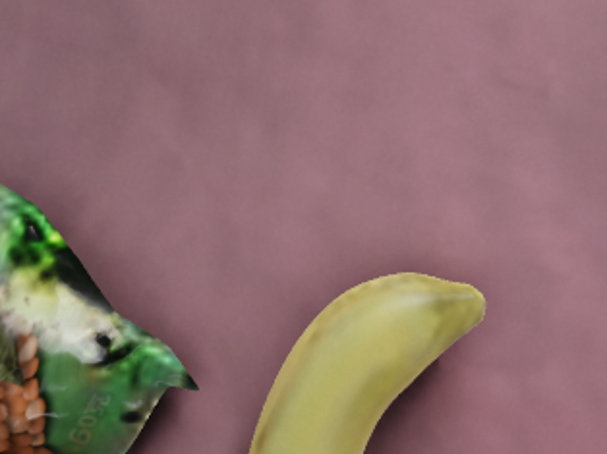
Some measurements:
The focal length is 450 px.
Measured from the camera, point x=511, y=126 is 150 mm away.
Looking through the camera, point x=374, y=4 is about 168 mm away.
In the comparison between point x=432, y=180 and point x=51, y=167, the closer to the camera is point x=432, y=180.
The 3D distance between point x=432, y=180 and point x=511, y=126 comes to 29 mm.
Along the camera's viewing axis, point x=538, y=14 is 154 mm out.
